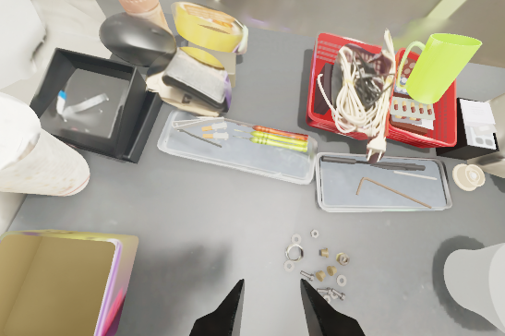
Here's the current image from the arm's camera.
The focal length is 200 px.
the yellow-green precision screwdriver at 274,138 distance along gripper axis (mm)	246
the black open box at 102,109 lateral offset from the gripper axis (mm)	239 to the left
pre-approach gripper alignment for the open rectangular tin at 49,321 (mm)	264 to the left, 137 down
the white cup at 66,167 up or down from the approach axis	up
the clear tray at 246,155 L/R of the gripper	left
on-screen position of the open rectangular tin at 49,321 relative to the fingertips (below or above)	below
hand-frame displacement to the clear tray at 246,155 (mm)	35 to the left, 62 up, 237 forward
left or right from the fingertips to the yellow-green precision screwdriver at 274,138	right
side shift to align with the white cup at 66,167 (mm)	239 to the left
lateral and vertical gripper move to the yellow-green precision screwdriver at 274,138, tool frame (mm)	12 to the right, 92 up
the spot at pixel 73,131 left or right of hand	left
